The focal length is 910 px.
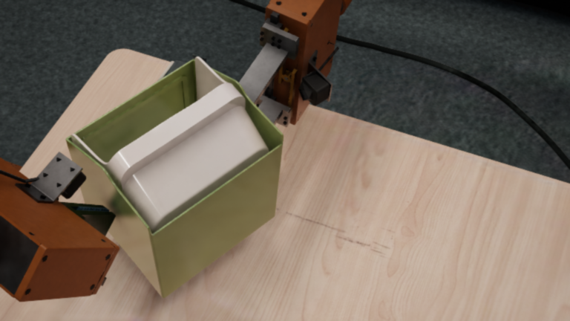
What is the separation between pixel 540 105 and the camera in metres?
1.890

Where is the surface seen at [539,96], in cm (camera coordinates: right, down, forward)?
(53.2, -13.4, 190.7)

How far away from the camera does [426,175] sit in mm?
990

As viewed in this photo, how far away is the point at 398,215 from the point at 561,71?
1129 mm

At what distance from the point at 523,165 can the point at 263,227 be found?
97.8 cm

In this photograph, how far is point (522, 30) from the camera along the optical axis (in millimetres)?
2031

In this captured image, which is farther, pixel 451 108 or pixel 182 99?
pixel 451 108

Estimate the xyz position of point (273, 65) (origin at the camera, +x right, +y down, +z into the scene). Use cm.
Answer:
(-1.1, -8.8, 84.7)

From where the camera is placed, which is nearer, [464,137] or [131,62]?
[131,62]

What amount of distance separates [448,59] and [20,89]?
91.0cm

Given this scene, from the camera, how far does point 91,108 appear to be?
1047 mm

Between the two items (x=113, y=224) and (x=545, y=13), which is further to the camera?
(x=545, y=13)

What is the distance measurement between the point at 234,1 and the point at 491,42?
0.581 meters

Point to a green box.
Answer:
(197, 205)

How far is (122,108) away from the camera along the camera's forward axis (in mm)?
819

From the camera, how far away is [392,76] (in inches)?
76.32

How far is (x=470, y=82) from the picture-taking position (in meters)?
1.929

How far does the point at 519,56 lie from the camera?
6.495ft
